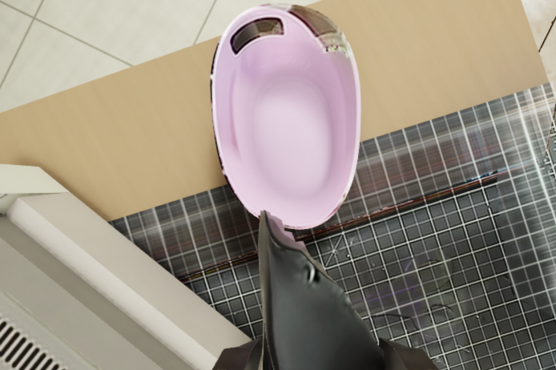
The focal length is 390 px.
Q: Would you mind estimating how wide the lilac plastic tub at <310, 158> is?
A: 100mm.
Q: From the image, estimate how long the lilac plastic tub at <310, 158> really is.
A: 153mm.
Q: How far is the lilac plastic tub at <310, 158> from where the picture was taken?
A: 329mm.
